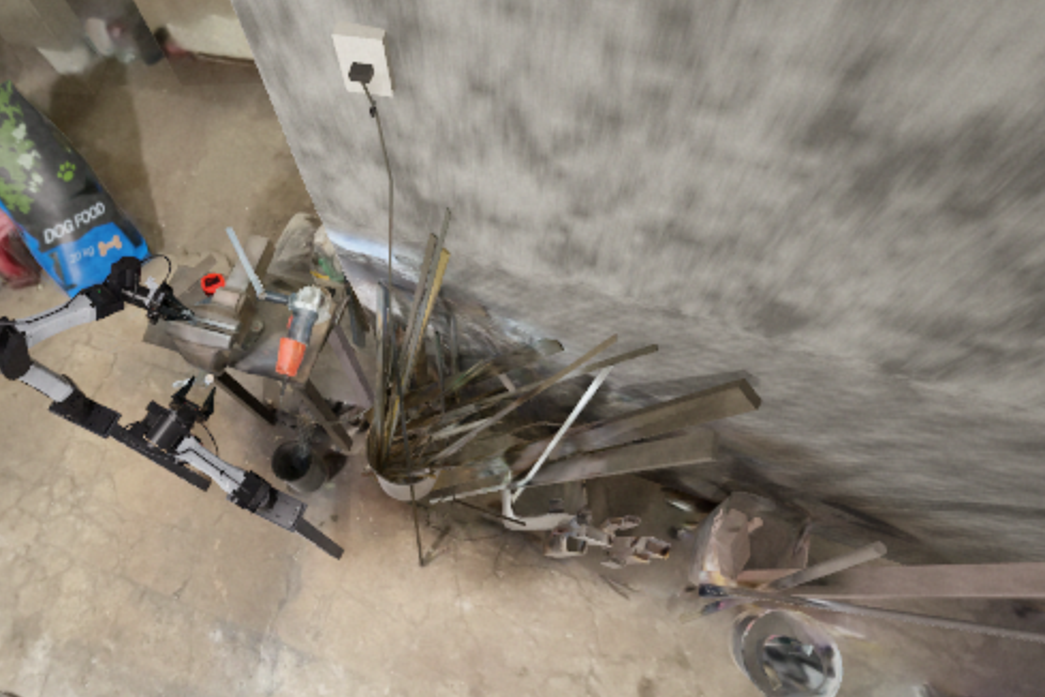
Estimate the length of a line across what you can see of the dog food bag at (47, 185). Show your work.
Real span ≈ 39.3 cm
Opposite edges: (10, 218), (83, 155)
Span in the image = √((83 − 10)² + (218 − 155)²) = 96 px
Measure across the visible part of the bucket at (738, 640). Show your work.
Real span ≈ 30.2 cm
Opposite edges: (754, 685), (822, 624)
Span in the image = √((822 − 754)² + (685 − 624)²) = 91 px
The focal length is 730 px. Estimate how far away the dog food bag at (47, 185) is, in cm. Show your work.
Depth = focal length × real span / span in the image = 730 × 39.3 / 96 = 298.8 cm
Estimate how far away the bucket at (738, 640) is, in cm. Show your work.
Depth = focal length × real span / span in the image = 730 × 30.2 / 91 = 242.3 cm
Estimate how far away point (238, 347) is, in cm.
211.7
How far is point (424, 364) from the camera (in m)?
2.435
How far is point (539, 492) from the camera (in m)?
2.729
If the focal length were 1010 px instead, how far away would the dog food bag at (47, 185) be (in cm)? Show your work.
Depth = focal length × real span / span in the image = 1010 × 39.3 / 96 = 413.5 cm
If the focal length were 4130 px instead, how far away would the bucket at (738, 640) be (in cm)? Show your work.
Depth = focal length × real span / span in the image = 4130 × 30.2 / 91 = 1370.6 cm
